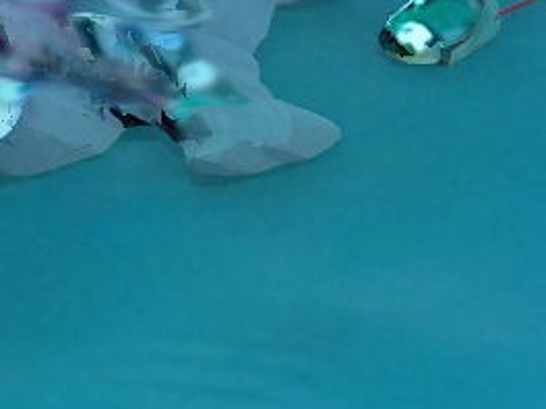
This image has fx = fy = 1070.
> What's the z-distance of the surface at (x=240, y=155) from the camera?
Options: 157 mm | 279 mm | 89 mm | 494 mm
279 mm
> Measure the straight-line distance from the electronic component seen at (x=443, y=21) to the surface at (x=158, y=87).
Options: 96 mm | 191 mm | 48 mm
96 mm
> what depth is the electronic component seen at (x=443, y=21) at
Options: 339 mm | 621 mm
339 mm
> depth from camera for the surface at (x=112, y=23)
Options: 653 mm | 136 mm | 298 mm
298 mm
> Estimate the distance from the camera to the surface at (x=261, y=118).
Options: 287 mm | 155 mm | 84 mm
287 mm
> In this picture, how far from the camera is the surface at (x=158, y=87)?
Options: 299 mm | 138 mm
299 mm
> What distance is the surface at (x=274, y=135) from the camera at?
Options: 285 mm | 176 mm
285 mm
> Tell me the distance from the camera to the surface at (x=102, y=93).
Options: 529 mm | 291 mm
291 mm
